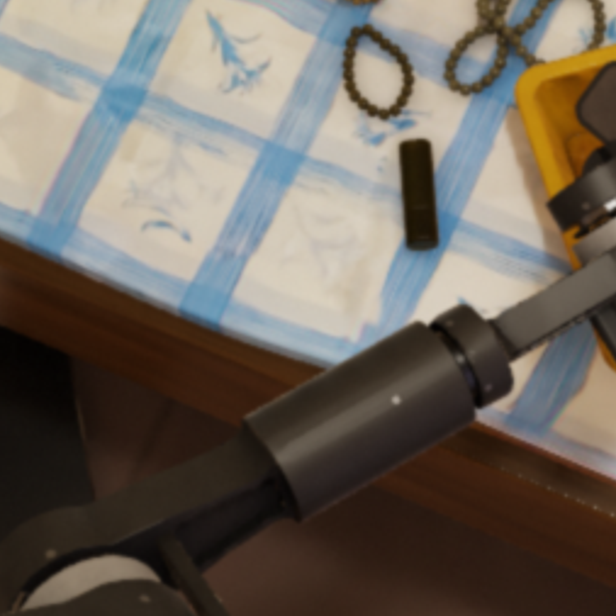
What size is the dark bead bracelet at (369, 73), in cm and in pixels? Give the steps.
Physical size ≈ 4.6 cm
Edges: (343, 73), (411, 73)
Size in the image = 411 - 343 = 68 px
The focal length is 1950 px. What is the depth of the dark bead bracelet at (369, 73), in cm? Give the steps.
Distance = focal length · physical size / size in the image = 1950 · 4.6 / 68 = 131.9 cm
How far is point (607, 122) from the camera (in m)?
1.16
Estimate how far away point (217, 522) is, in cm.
95.3
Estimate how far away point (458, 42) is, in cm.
134.0
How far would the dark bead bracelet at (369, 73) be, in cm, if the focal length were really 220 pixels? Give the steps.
Distance = focal length · physical size / size in the image = 220 · 4.6 / 68 = 14.9 cm
